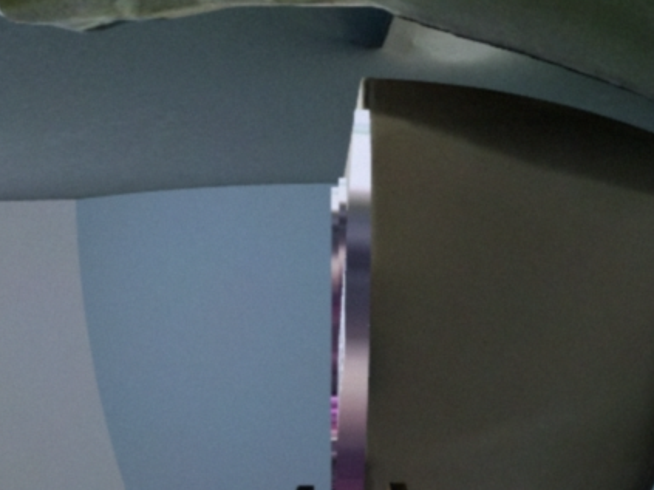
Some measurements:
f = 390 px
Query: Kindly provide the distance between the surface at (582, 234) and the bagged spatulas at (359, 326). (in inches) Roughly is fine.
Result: Approx. 4 inches.
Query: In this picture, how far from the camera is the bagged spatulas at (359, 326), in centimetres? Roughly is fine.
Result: Approx. 10 centimetres.
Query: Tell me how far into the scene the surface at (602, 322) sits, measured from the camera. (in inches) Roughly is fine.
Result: Approx. 5 inches.
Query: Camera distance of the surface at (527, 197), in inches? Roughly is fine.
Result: Approx. 5 inches.
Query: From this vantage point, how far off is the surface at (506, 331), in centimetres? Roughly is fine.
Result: Approx. 13 centimetres.
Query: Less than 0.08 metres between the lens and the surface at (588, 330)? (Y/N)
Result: N.
